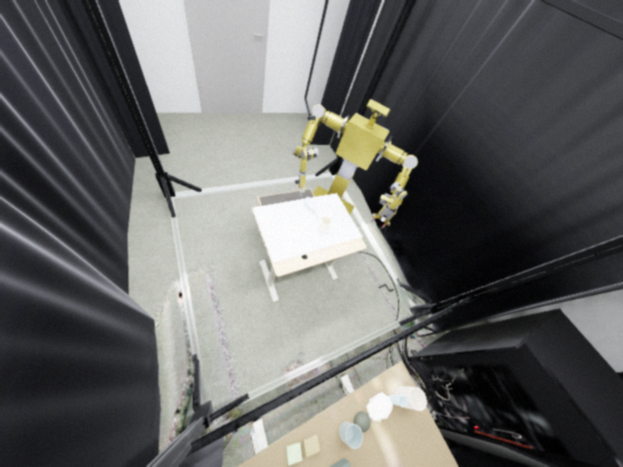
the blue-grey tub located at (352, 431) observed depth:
1.09 m
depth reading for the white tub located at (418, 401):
1.17 m
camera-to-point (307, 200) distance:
1.85 m
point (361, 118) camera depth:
1.68 m
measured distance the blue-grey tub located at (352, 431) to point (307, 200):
1.49 m
